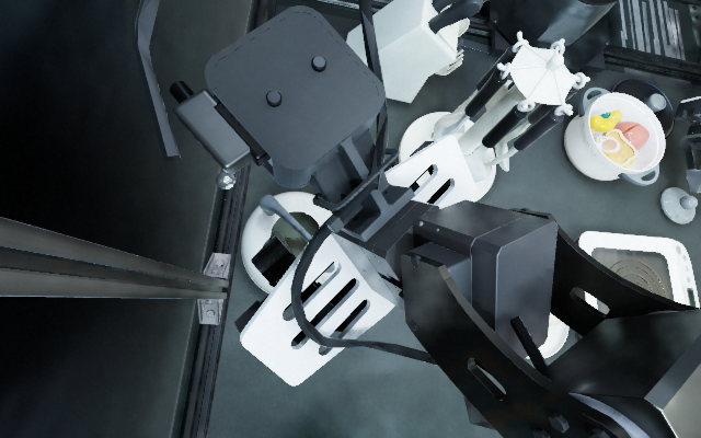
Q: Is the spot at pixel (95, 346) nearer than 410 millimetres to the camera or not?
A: yep
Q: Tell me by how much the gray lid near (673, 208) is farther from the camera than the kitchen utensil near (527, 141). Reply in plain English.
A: Looks like 171 millimetres.
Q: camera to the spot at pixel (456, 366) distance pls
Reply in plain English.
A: It's roughly 101 millimetres from the lens.
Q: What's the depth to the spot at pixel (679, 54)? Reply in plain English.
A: The spot at pixel (679, 54) sits about 596 millimetres away.
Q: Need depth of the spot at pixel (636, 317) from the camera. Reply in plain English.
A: Roughly 100 millimetres.
